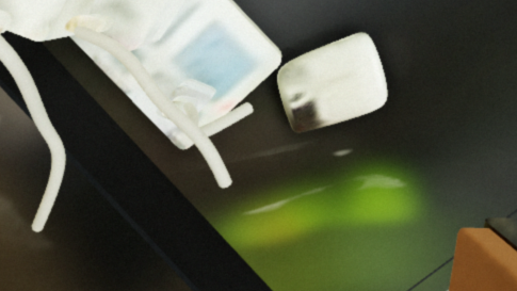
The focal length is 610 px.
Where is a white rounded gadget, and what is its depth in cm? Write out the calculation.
Pixel: (332, 77)
Endpoints: (282, 100), (382, 66)
Apparent size = √((382 − 282)² + (100 − 66)²) = 106 px
Real size ≈ 5.4 cm
Distance = focal length × real size / apparent size = 610 × 5.4 / 106 = 31.1 cm
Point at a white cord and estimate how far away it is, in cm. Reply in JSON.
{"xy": [36, 101], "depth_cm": 20.7}
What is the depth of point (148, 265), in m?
0.390
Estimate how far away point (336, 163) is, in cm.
35.3
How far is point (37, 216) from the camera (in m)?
0.275
